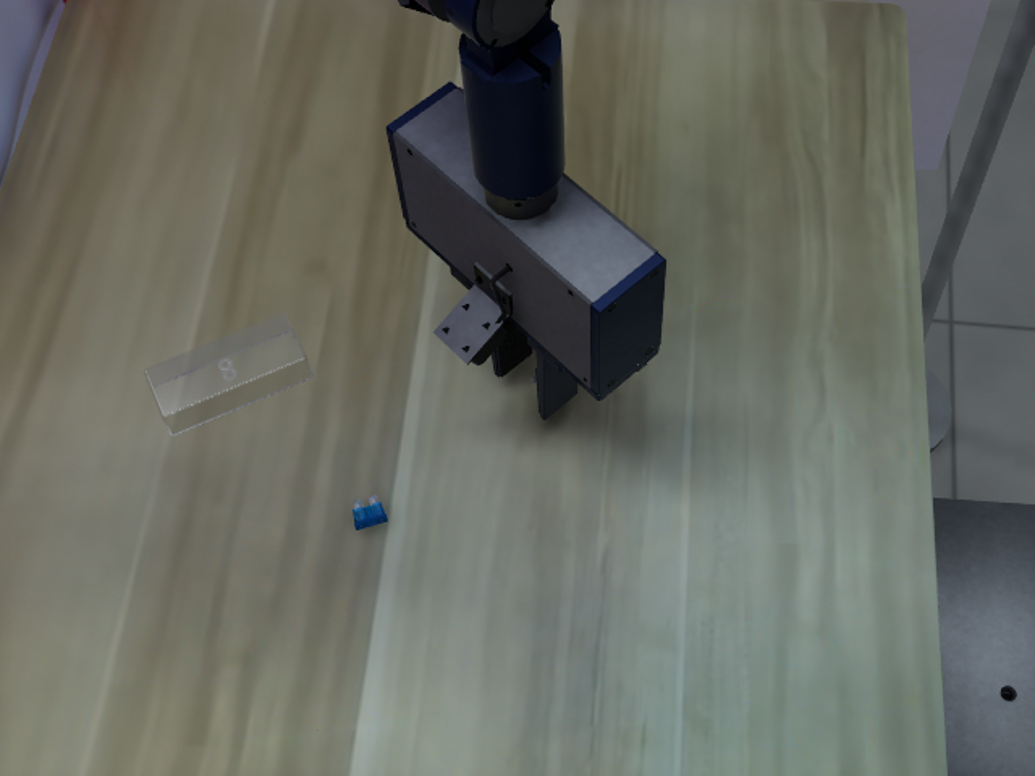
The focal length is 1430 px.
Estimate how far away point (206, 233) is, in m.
0.93
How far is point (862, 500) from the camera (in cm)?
81.0
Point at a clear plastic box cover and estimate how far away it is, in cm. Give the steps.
Position in the image: (225, 382)
Edges: (155, 404), (300, 343)
Size in the image = √((300 − 155)² + (404 − 343)²) = 157 px
Physical size ≈ 9.2 cm
Distance = focal length × physical size / size in the image = 1430 × 9.2 / 157 = 83.8 cm
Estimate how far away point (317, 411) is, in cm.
85.7
